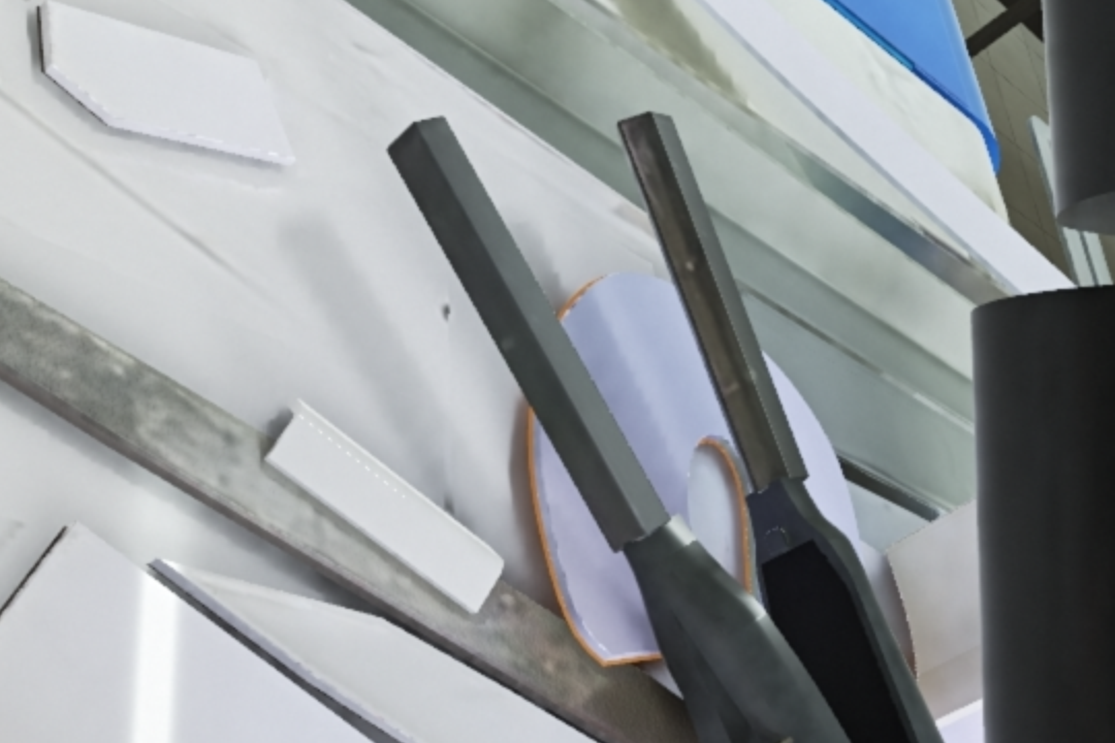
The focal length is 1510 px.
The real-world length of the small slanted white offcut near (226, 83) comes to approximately 2.0 in.
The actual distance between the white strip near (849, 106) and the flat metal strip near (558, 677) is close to 15.4 in.
